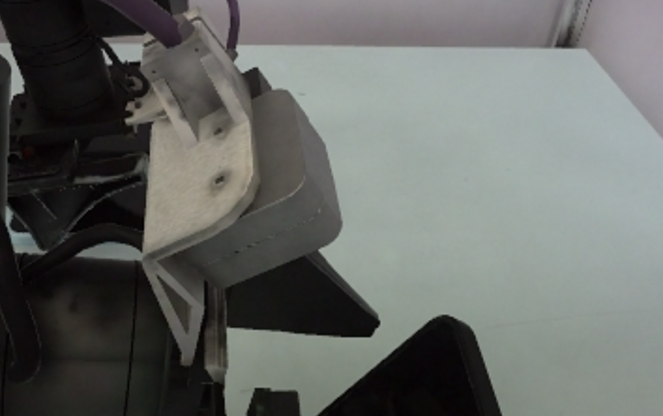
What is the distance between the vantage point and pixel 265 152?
197 millimetres

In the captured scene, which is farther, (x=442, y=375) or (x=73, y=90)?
(x=73, y=90)

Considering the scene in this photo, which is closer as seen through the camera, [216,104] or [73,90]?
[216,104]

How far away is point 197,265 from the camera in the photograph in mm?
197

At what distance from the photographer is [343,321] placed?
13.78 inches

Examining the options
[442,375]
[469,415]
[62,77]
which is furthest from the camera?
[62,77]

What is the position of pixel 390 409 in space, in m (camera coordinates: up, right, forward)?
(-0.089, 0.026, 0.345)

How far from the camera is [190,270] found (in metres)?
0.204

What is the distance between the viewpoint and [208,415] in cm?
25.8

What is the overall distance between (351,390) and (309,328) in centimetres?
4.2

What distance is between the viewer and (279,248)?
0.197 m

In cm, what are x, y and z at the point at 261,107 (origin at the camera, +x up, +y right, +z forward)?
(2.7, -1.9, 20.9)

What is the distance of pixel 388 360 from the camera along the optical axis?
0.358m

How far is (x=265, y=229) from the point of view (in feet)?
0.624

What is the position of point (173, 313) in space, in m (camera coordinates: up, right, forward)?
(-0.028, -0.042, 0.203)

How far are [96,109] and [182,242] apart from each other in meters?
0.386

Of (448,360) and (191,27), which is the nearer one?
(191,27)

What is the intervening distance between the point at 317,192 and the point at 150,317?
0.284 feet

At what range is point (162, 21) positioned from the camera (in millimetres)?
192

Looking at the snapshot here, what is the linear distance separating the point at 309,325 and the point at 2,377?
148 millimetres

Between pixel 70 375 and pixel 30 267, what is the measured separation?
0.036 m

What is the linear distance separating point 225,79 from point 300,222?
4.4 cm

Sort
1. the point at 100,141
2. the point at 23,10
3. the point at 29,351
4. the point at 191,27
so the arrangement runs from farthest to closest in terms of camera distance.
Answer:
the point at 100,141 > the point at 23,10 > the point at 29,351 > the point at 191,27
